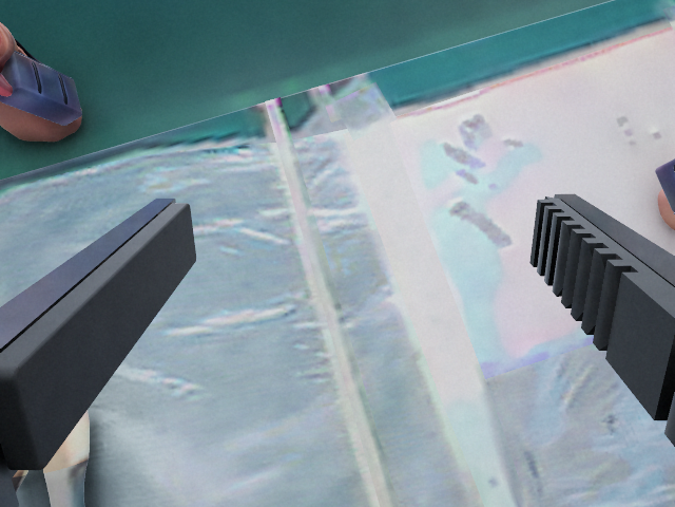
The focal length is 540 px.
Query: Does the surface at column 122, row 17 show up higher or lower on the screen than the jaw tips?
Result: Higher.
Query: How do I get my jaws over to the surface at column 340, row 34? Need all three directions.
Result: Left by 0.5 in / up by 1.5 in / forward by 11.6 in.
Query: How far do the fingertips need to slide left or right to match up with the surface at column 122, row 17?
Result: Left by 6.4 in.
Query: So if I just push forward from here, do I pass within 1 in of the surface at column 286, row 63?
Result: No.
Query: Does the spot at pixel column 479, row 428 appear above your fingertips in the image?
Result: No.
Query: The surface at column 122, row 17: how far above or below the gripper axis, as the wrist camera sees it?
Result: Up by 1.9 in.
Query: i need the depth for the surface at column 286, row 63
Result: Approx. 14.1 in.
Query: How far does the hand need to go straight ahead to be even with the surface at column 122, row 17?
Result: Approx. 12.0 in.
